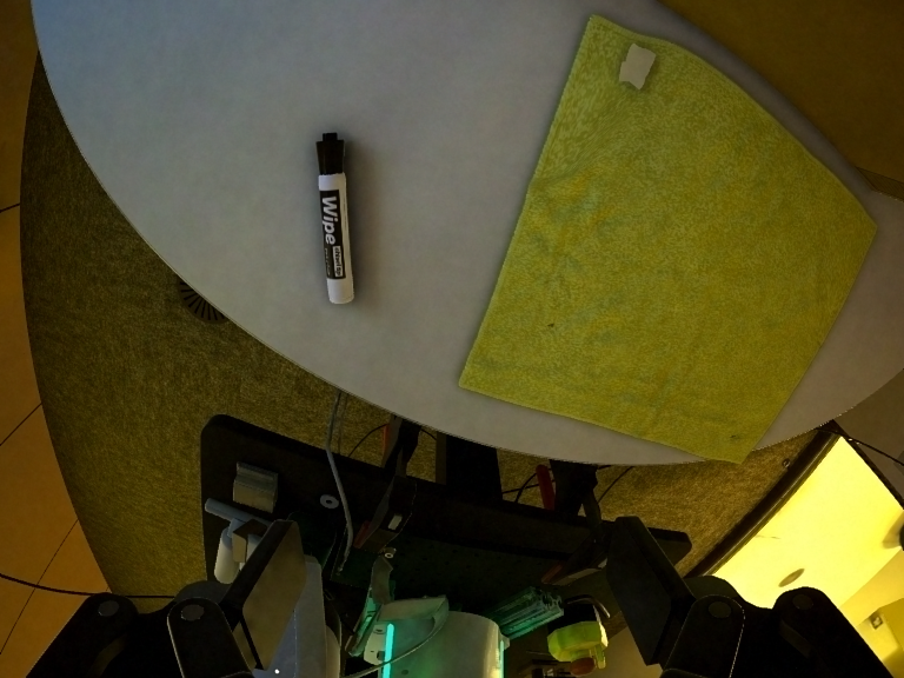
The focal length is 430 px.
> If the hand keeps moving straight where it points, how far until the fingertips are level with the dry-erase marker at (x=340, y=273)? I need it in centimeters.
Roughly 18.9 cm.
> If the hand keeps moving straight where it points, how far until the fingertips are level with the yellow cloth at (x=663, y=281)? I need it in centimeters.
Roughly 20.6 cm.
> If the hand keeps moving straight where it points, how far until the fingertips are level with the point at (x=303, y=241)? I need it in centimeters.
Roughly 20.0 cm.
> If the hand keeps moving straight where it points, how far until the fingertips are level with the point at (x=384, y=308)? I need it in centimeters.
Roughly 21.8 cm.
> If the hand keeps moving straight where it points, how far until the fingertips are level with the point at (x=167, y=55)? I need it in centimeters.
Roughly 14.8 cm.
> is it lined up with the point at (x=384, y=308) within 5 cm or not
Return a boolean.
false
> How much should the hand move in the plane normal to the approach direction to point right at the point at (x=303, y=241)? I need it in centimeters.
Left by 11.1 cm and up by 9.8 cm.
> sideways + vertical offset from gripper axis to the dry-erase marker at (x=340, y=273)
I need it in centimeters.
Left by 7.9 cm and up by 7.3 cm.
